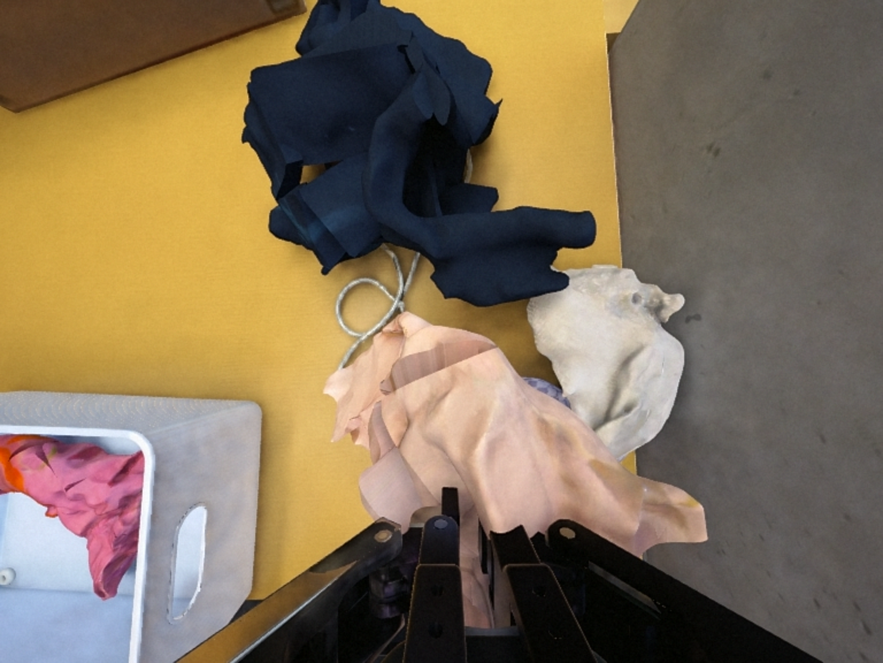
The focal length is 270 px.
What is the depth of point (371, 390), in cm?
21.7
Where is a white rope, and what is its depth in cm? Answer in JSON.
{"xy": [402, 289], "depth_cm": 38.6}
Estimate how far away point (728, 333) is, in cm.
25.2
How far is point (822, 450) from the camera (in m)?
0.193
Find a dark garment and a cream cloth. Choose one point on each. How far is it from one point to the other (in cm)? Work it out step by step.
Dark garment: at (381, 81), depth ≈ 22.3 cm
Cream cloth: at (596, 335), depth ≈ 28.7 cm
Gap across the image ≈ 29.5 cm
Depth gap = 28.7 − 22.3 = 6.4 cm
Distance = √(gap across the image² + depth gap²) = √(29.5² + 6.4²) = 30.2 cm
